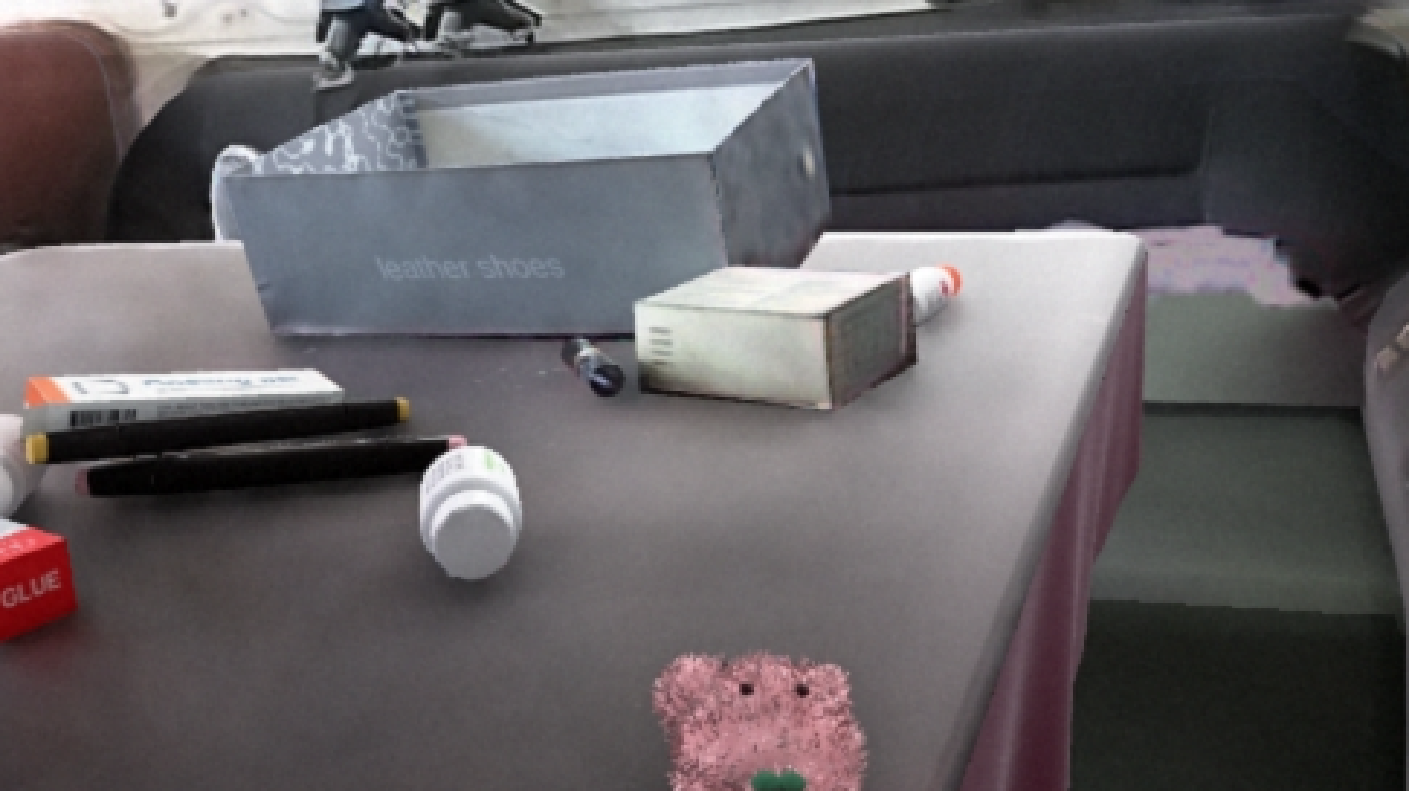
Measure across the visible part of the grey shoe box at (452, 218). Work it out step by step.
True size: about 34.1 cm
Endpoints: (241, 235), (828, 190)
Size in the image = sqrt((828 - 241)^2 + (235 - 190)^2) = 589 px
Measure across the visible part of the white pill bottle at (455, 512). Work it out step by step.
True size: about 3.3 cm
Endpoints: (420, 512), (521, 512)
Size in the image = 521 - 420 = 101 px
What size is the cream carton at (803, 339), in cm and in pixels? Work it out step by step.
True size: about 13.3 cm
Endpoints: (635, 333), (915, 343)
Size in the image = sqrt((915 - 635)^2 + (343 - 333)^2) = 280 px
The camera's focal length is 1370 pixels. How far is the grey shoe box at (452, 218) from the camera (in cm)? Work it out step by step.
Distance from the camera = focal length * true size / size in the image = 1370 * 34.1 / 589 = 79.3 cm
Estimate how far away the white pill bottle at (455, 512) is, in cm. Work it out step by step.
Distance from the camera = focal length * true size / size in the image = 1370 * 3.3 / 101 = 44.8 cm
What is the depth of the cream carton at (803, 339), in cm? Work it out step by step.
Distance from the camera = focal length * true size / size in the image = 1370 * 13.3 / 280 = 65.1 cm
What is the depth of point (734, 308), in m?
0.619
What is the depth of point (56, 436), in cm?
53.0
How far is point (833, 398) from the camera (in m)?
0.604
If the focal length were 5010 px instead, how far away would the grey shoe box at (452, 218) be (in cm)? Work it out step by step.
Distance from the camera = focal length * true size / size in the image = 5010 * 34.1 / 589 = 290.1 cm
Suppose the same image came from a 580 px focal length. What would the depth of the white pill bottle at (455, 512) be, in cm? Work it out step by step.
Distance from the camera = focal length * true size / size in the image = 580 * 3.3 / 101 = 19.0 cm
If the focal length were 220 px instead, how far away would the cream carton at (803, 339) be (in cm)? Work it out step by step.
Distance from the camera = focal length * true size / size in the image = 220 * 13.3 / 280 = 10.4 cm
